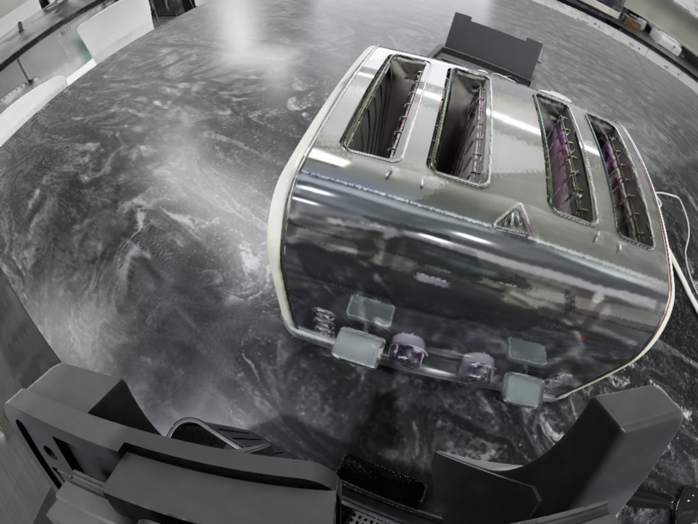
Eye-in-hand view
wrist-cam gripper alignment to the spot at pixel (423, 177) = 0.03 m right; 0.12 m up
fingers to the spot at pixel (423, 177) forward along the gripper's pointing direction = 0.07 m
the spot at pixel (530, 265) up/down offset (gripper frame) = 0.08 m up
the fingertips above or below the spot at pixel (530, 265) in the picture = below
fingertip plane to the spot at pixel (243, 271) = 0.21 m
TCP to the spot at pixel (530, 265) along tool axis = 0.05 m
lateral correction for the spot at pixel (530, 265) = 0.09 m right
